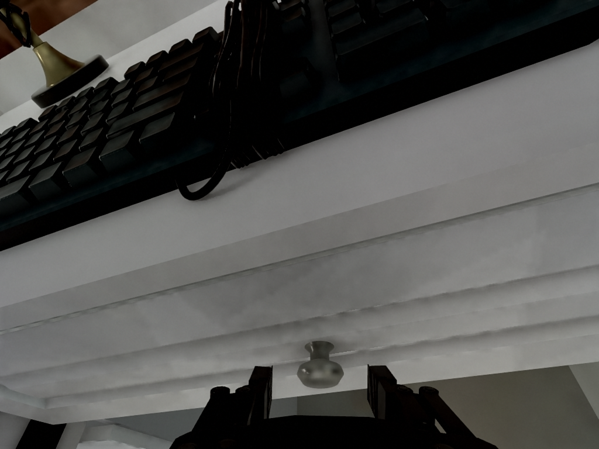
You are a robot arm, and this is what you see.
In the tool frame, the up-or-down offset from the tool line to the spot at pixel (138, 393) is 45 mm down.
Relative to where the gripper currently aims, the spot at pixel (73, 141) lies 136 mm to the left and 123 mm up.
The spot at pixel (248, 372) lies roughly 74 mm from the fingertips.
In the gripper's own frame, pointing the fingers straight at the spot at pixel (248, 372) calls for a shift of 44 mm to the left and 19 mm down.
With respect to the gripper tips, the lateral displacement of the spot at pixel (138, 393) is 129 mm to the left.
